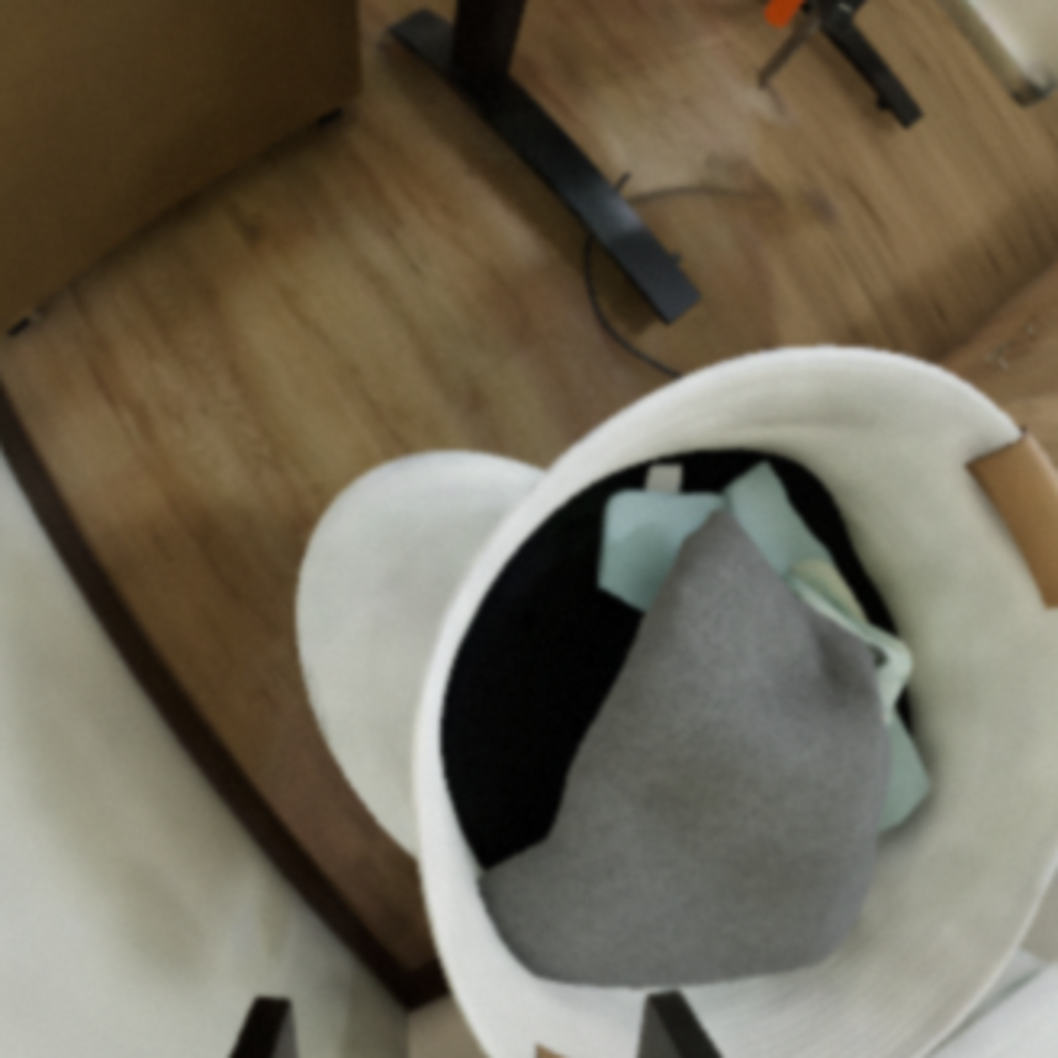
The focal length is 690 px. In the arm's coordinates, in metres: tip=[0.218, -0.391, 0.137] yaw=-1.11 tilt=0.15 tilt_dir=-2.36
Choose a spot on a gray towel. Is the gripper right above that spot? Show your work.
Gray towel: at (699, 770)
Where the gripper would land: (432, 765)
Error right in the picture ≈ 0.127 m
Error up in the picture ≈ -0.019 m
Picture right, in the arm's axes = (cos(yaw), sin(yaw)) = (cos(-1.11), sin(-1.11)) = (0.445, -0.896)
Picture up, in the arm's axes = (-sin(yaw), cos(yaw)) = (0.896, 0.445)
Move = error right × picture right + error up × picture up = 0.127 × (0.445, -0.896) + (-0.019) × (0.896, 0.445) = (0.039, -0.122) m
New position = tip + move = (0.218, -0.391) + (0.039, -0.122) = (0.257, -0.513) m
Length of the move = √(0.039² + (-0.122)²) = 0.128 m
Lined up (within 0.02 m)? 0.128 ≥ 0.02, so no
